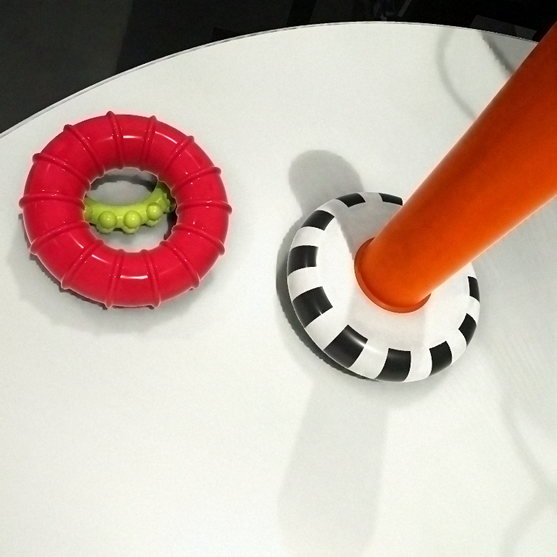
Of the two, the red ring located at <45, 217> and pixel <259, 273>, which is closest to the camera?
the red ring located at <45, 217>
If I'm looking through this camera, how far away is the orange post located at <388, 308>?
258 mm
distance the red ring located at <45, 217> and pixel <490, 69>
341 mm
